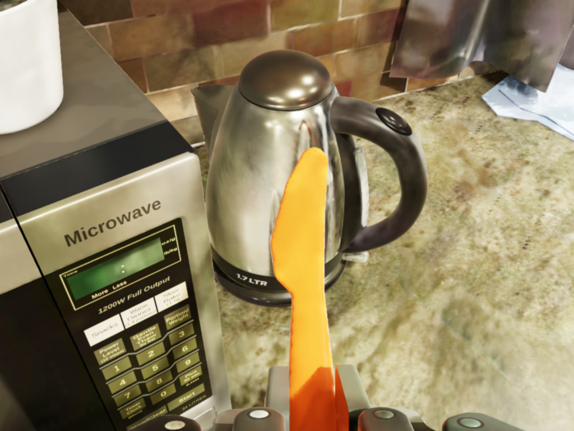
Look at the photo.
Query: Using depth, how far is the point at (x=452, y=4) from the point at (x=152, y=201)?
Result: about 24.2 inches
Query: Say the depth of the point at (x=262, y=352).
Result: about 21.5 inches
Query: Tell me if the point at (x=545, y=266) is nearer to the camera than 10 inches.
Result: no
Query: how far away is the point at (x=544, y=360) from the camera in this shot
Result: about 21.3 inches
Query: If I'm looking through this camera, how far away is the point at (x=390, y=363)?
Result: about 21.2 inches
Query: Who's farther from the camera here, the point at (x=152, y=201) or the point at (x=218, y=250)?
Result: the point at (x=218, y=250)
Query: need distance the point at (x=218, y=250) to the point at (x=262, y=352)
Result: about 4.4 inches
Query: For this image, determine the depth of the point at (x=452, y=4).
Result: about 29.3 inches
